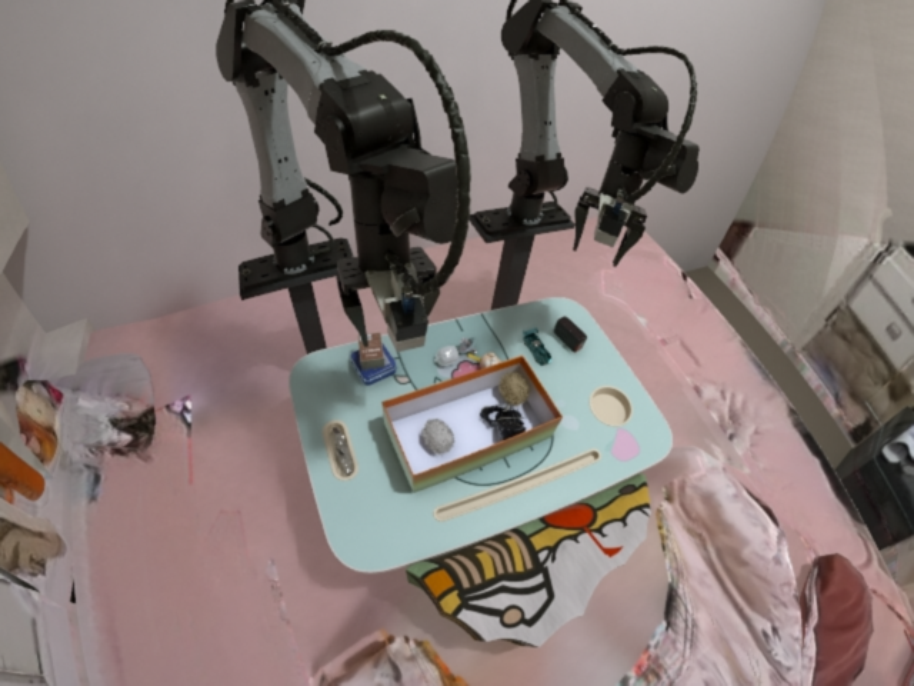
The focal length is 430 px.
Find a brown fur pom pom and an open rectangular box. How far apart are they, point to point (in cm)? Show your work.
Brown fur pom pom: pixel (509, 389), depth ~ 67.5 cm
Open rectangular box: pixel (484, 443), depth ~ 65.3 cm
Offset across the image ~ 9.2 cm
Depth offset = 67.5 - 65.3 = 2.2 cm
Distance = sqrt(offset across the image**2 + depth offset**2) = sqrt(9.2**2 + 2.2**2) = 9.5 cm
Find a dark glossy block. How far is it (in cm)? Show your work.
Location: (570, 329)
Opposite edges: (557, 320), (582, 346)
Span in pixels = sqrt((582 - 557)**2 + (346 - 320)**2) = 36 px
Actual span ~ 6.7 cm
Distance from the camera = focal length * actual span / span in pixels = 430 * 6.7 / 36 = 80.0 cm
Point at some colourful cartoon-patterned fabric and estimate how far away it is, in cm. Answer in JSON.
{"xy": [496, 595], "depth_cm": 46.8}
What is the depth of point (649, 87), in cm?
47.3
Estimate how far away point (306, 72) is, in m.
0.332
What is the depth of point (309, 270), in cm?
68.8
